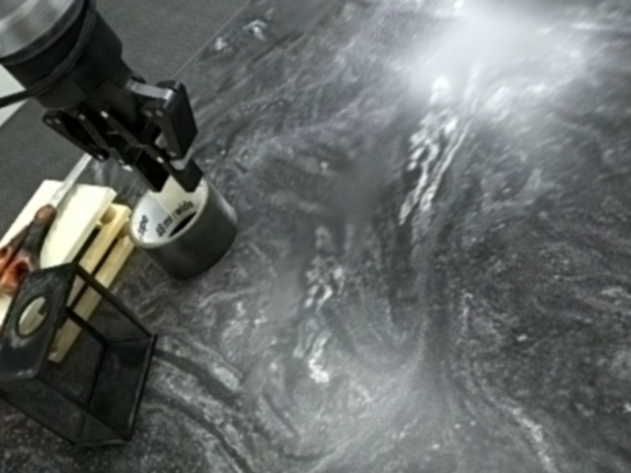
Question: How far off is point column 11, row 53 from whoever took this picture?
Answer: Maybe 0.508 meters.

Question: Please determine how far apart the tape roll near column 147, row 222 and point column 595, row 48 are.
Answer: Somewhere around 0.413 meters.

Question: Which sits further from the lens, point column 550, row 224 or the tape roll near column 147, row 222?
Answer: The farther one is the tape roll near column 147, row 222.

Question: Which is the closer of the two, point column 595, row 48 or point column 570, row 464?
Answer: point column 570, row 464

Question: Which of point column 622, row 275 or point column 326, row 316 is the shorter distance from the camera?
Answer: Closer: point column 622, row 275

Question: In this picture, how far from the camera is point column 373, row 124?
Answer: Around 0.727 meters.

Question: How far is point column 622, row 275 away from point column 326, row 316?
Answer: 0.213 meters or so.

